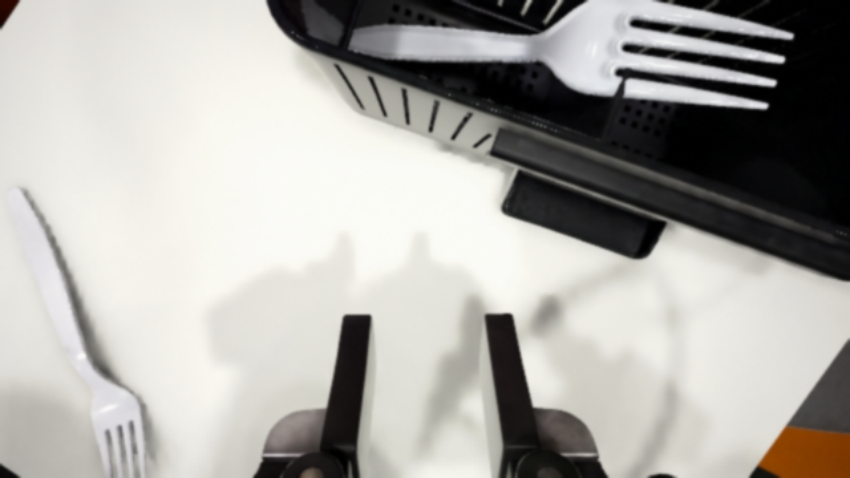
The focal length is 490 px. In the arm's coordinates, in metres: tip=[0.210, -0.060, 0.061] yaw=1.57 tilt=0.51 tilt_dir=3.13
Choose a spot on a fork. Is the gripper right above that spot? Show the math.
Fork: at (32, 233)
Spot straight below the gripper: (425, 266)
Offset right in the picture ≈ -0.190 m
Offset up in the picture ≈ 0.018 m
Picture right, in the arm's axes = (cos(yaw), sin(yaw)) = (cos(1.57), sin(1.57)) = (0.001, 1.000)
Picture up, in the arm's axes = (-sin(yaw), cos(yaw)) = (-1.000, 0.001)
Move = offset right × picture right + offset up × picture up = -0.190 × (0.001, 1.000) + 0.018 × (-1.000, 0.001) = (-0.018, -0.190) m
New position = tip + move = (0.210, -0.060) + (-0.018, -0.190) = (0.192, -0.250) m
Distance to move = √((-0.018)² + (-0.190)²) = 0.191 m
Lined up (within 0.02 m)? 0.191 ≥ 0.02, so no
